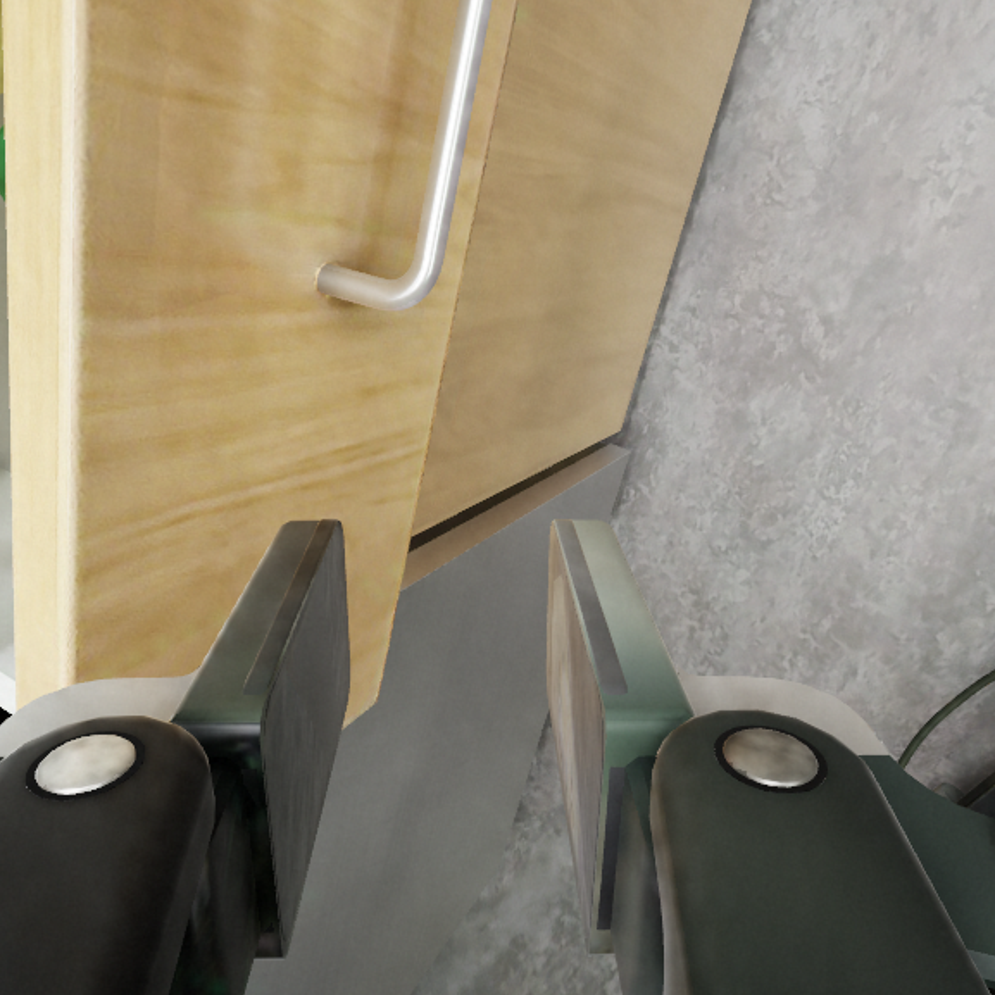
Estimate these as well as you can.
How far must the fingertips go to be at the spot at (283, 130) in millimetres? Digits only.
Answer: 136
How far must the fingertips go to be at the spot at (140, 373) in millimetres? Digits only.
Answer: 110
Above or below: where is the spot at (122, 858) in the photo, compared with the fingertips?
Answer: below
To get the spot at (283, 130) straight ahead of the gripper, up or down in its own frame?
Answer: up
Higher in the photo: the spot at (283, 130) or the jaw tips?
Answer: the spot at (283, 130)
